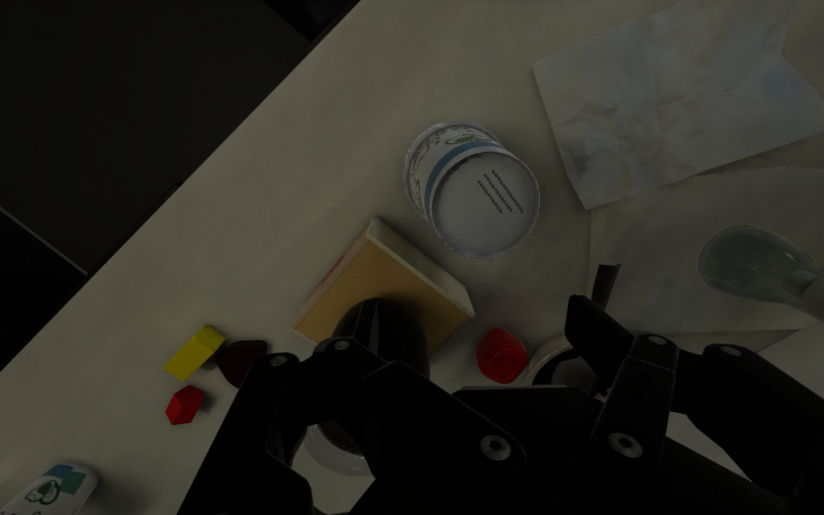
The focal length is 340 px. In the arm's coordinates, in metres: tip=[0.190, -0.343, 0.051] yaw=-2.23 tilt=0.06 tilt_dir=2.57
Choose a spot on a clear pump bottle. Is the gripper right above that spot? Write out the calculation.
Clear pump bottle: pixel (771, 261)
Spot straight below the gripper: (440, 226)
Offset right in the picture ≈ 0.309 m
Offset up in the picture ≈ -0.038 m
Picture right, in the arm's axes = (cos(yaw), sin(yaw)) = (cos(-2.23), sin(-2.23)) = (-0.612, -0.790)
Picture up, in the arm's axes = (-sin(yaw), cos(yaw)) = (0.790, -0.612)
Move = offset right · picture right + offset up · picture up = 0.309 · (-0.612, -0.790) + (-0.038) · (0.790, -0.612) = (-0.219, -0.221) m
Goal = tip + move = (0.190, -0.343) + (-0.219, -0.221) = (-0.029, -0.564) m
Length of the move = √((-0.219)² + (-0.221)²) = 0.311 m
Lined up (within 0.02 m)? 0.311 ≥ 0.02, so no
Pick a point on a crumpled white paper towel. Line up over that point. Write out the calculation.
Crumpled white paper towel: pixel (696, 95)
Spot straight below the gripper: (440, 226)
Offset right in the picture ≈ 0.243 m
Offset up in the picture ≈ 0.106 m
Picture right, in the arm's axes = (cos(yaw), sin(yaw)) = (cos(-2.23), sin(-2.23)) = (-0.612, -0.790)
Picture up, in the arm's axes = (-sin(yaw), cos(yaw)) = (0.790, -0.612)
Move = offset right · picture right + offset up · picture up = 0.243 · (-0.612, -0.790) + 0.106 · (0.790, -0.612) = (-0.065, -0.257) m
Goal = tip + move = (0.190, -0.343) + (-0.065, -0.257) = (0.125, -0.600) m
Length of the move = √((-0.065)² + (-0.257)²) = 0.265 m
Lined up already (within 0.02 m)? 0.265 ≥ 0.02, so no
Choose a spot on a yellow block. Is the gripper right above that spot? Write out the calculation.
Yellow block: pixel (184, 361)
Spot straight below the gripper: (440, 226)
Offset right in the picture ≈ -0.281 m
Offset up in the picture ≈ -0.167 m
Picture right, in the arm's axes = (cos(yaw), sin(yaw)) = (cos(-2.23), sin(-2.23)) = (-0.612, -0.790)
Picture up, in the arm's axes = (-sin(yaw), cos(yaw)) = (0.790, -0.612)
Move = offset right · picture right + offset up · picture up = -0.281 · (-0.612, -0.790) + (-0.167) · (0.790, -0.612) = (0.040, 0.324) m
Goal = tip + move = (0.190, -0.343) + (0.040, 0.324) = (0.230, -0.019) m
Length of the move = √(0.040² + 0.324²) = 0.326 m
Lined up (within 0.02 m)? 0.326 ≥ 0.02, so no
